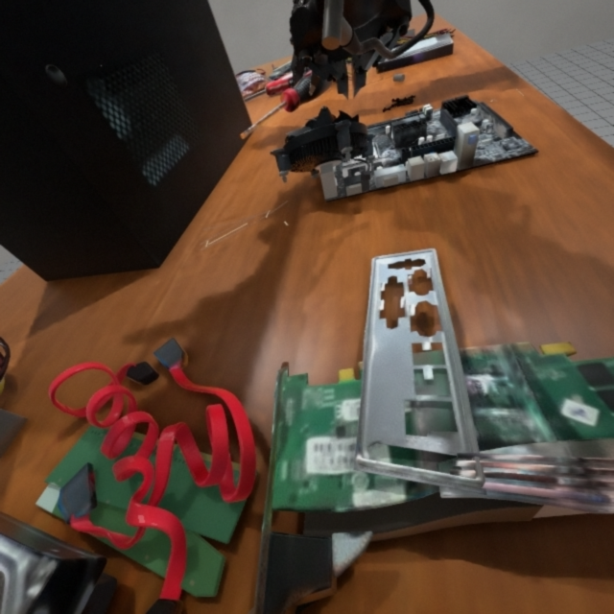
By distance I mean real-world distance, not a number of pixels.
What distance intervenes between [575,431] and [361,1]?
264 millimetres

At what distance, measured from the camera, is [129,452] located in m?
0.188

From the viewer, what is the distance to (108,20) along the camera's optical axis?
0.289 m

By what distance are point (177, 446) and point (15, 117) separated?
28.0 cm

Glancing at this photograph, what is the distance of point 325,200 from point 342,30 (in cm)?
20.1

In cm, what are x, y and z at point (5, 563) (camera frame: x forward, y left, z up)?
(12.4, 12.8, -10.9)

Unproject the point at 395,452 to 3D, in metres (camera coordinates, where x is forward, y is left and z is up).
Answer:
(0.129, -0.039, -0.064)

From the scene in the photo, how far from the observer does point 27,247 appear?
0.339m

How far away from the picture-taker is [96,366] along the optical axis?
0.659 feet

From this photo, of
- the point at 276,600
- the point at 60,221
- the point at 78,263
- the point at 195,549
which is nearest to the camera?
the point at 276,600

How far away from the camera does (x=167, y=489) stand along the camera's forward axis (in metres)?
0.165

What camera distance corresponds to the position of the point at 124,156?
29.7 centimetres

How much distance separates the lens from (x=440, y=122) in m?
0.386

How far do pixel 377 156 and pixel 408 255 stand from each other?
0.182 m

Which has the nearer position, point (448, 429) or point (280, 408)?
point (448, 429)

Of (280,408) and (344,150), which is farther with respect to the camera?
(344,150)

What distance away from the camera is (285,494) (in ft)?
0.429
